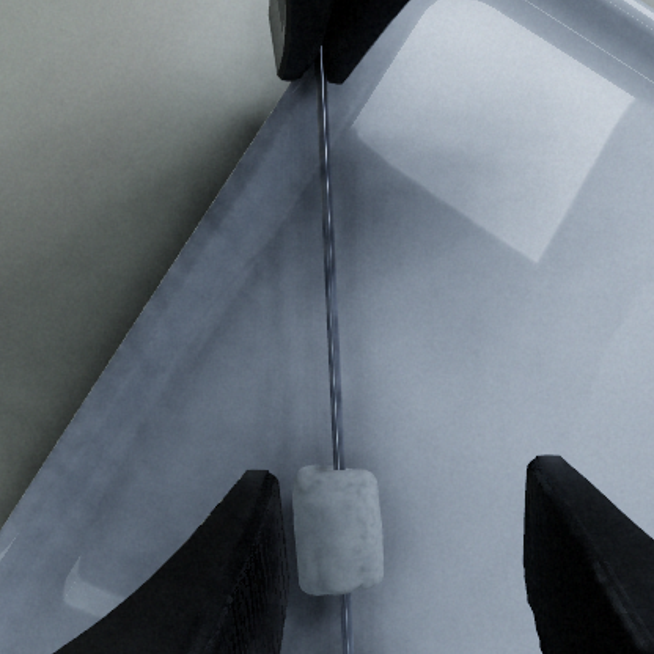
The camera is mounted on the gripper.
**Depth estimate for the metal skewer at (323,131), please.
A) 324 mm
B) 162 mm
C) 229 mm**
B

**In this picture, how far from the camera is the surface at (285,246)?
A) 88 mm
B) 185 mm
C) 128 mm
D) 269 mm**
B

**What's the distance to the surface at (10,475) from the camera position?
A) 177 mm
B) 124 mm**
A

